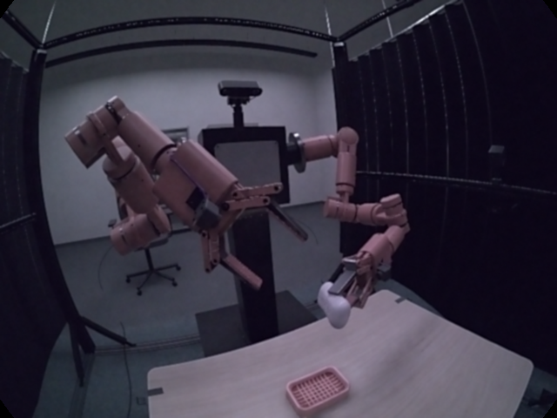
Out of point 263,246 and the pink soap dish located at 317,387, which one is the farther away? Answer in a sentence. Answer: The farther one is point 263,246.
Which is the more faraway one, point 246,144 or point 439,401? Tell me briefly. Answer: Farther: point 246,144
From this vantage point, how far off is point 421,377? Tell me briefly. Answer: 13.9 inches.
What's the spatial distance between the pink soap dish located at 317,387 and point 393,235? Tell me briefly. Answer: Just about 15.3 inches.
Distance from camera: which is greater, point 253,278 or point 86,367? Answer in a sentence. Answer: That would be point 86,367.
